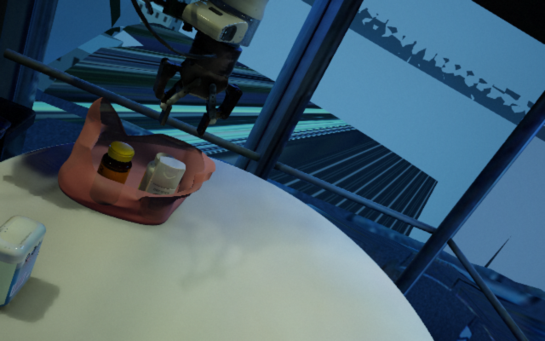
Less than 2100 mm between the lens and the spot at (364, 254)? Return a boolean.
true
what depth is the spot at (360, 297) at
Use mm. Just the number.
856
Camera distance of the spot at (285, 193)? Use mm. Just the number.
1092
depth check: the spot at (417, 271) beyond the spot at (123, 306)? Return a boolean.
true
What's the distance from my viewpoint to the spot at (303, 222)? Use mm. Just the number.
1009
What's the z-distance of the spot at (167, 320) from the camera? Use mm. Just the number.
574
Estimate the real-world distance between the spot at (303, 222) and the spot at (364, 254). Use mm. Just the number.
173
